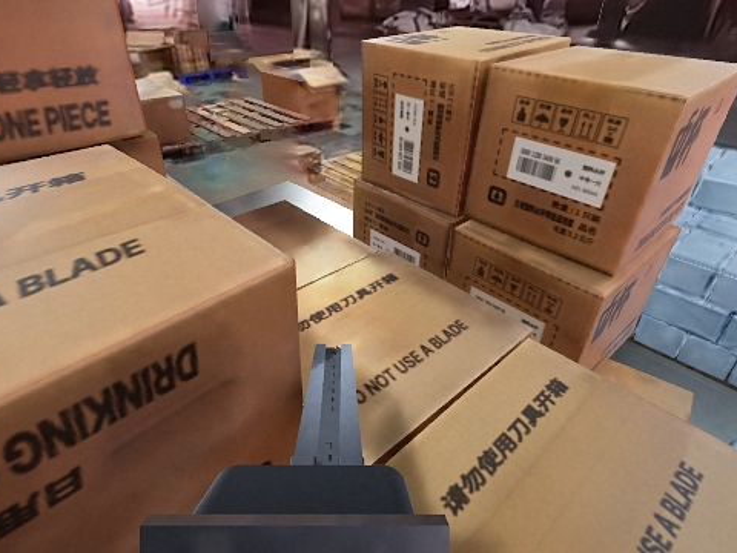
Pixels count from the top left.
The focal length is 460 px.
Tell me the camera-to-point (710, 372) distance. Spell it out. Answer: one thousand six hundred thirty millimetres
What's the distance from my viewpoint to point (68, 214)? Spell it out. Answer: one hundred thirty-five millimetres
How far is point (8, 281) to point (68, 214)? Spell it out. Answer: thirty-six millimetres
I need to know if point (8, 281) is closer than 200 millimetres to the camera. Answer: yes
